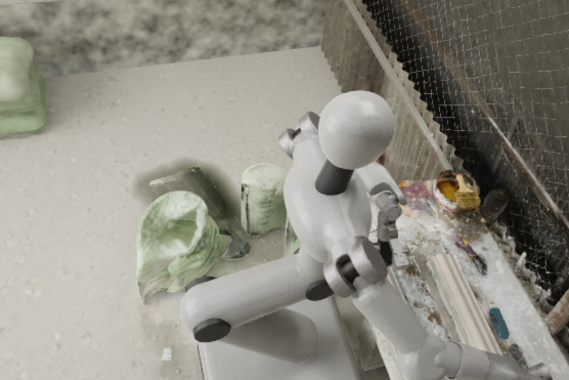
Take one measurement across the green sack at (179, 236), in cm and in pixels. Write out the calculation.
True size ≈ 36.3 cm
Opposite edges: (137, 268), (209, 215)
Apparent size = √((209 − 137)² + (268 − 215)²) = 89 px
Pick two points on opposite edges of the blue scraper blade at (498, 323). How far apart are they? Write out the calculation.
True size ≈ 10.5 cm
Opposite edges: (492, 308), (505, 338)
Apparent size = √((505 − 492)² + (338 − 308)²) = 33 px
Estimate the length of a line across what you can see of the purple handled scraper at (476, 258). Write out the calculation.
True size ≈ 16.7 cm
Opposite edges: (457, 233), (487, 272)
Apparent size = √((487 − 457)² + (272 − 233)²) = 49 px
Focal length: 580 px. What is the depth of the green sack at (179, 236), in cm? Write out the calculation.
Distance = focal length × true size / apparent size = 580 × 36.3 / 89 = 236.6 cm
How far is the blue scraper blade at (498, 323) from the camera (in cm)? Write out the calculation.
Distance = focal length × true size / apparent size = 580 × 10.5 / 33 = 184.5 cm
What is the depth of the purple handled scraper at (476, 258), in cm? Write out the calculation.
Distance = focal length × true size / apparent size = 580 × 16.7 / 49 = 197.7 cm
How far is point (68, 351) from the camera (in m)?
2.408
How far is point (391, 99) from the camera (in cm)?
294.7
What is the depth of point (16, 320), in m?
2.467
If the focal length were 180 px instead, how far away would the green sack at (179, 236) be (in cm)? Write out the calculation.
Distance = focal length × true size / apparent size = 180 × 36.3 / 89 = 73.4 cm
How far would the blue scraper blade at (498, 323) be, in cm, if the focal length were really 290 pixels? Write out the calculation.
Distance = focal length × true size / apparent size = 290 × 10.5 / 33 = 92.3 cm
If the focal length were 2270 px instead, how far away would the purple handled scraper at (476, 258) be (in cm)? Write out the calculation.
Distance = focal length × true size / apparent size = 2270 × 16.7 / 49 = 773.7 cm
